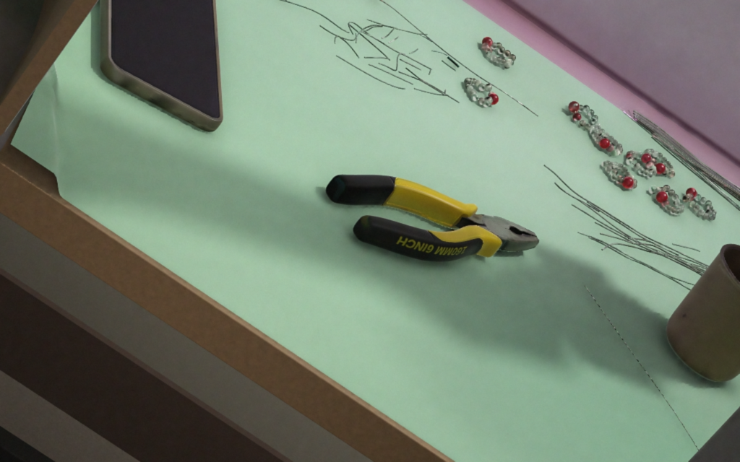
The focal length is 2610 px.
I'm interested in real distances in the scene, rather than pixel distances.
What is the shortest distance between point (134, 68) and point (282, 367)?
0.685 feet

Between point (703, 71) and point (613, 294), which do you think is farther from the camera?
point (703, 71)

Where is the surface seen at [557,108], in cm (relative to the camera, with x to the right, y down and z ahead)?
(12.9, -8.4, 179.0)

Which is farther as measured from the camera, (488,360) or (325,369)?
(488,360)

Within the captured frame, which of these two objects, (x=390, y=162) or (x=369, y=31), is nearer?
(x=390, y=162)

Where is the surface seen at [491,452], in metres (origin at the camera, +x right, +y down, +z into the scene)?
(0.064, 0.117, 1.375)

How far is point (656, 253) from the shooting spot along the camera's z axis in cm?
170.2

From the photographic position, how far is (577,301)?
62.12 inches

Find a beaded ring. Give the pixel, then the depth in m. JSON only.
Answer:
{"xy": [669, 171], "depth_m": 1.815}

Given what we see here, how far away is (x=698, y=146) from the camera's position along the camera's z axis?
1.902 meters

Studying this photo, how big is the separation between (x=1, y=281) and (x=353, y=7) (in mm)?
860

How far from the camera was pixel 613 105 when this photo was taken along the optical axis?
6.106 ft

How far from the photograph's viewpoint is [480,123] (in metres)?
1.691

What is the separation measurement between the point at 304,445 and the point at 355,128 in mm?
993

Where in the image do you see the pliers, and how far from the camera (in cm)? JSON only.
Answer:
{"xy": [433, 245], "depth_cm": 148.2}

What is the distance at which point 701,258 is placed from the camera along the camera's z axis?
174.7cm

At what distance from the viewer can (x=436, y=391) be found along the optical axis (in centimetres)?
138.7

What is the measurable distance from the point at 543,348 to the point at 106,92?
295 mm

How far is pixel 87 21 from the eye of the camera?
57.57 inches
